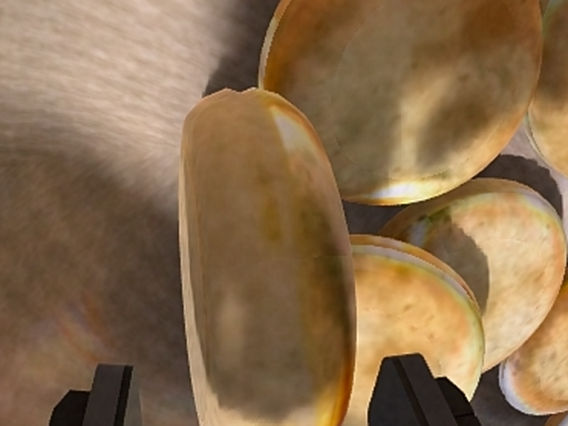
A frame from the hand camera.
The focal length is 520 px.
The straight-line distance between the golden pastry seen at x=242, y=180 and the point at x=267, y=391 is 3.6 centimeters.
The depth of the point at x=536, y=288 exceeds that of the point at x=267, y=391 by 11.4 centimeters.
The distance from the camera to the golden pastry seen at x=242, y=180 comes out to 9.0 centimeters.
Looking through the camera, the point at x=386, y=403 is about 9.7 centimeters away.
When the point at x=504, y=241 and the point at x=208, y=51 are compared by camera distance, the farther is the point at x=504, y=241.
